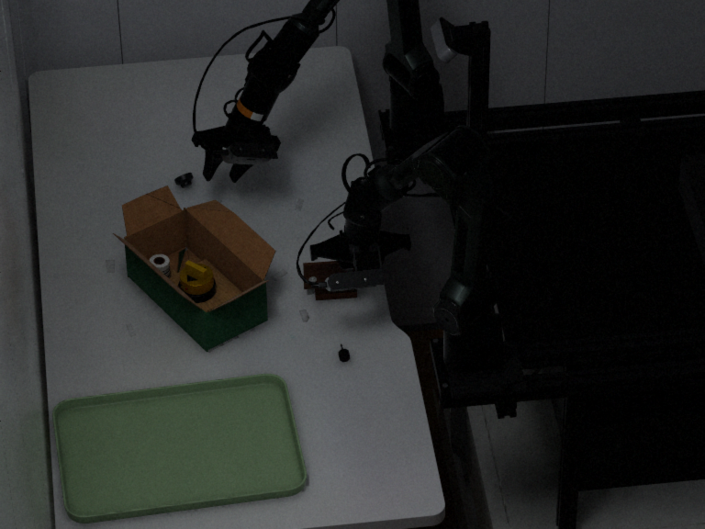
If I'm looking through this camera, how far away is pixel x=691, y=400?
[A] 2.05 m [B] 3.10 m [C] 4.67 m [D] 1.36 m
C
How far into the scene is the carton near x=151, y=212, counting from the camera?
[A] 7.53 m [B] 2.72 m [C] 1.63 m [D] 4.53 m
D
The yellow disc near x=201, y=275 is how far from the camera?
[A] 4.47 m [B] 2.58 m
A
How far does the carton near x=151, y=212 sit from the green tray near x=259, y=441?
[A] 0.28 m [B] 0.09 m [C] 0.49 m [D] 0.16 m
C
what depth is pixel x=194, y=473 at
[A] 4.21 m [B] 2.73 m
A
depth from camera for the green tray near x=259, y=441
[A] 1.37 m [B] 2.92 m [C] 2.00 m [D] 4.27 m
D
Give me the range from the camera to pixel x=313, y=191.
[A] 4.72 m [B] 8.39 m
A
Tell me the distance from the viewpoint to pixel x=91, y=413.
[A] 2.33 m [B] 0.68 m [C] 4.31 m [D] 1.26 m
C
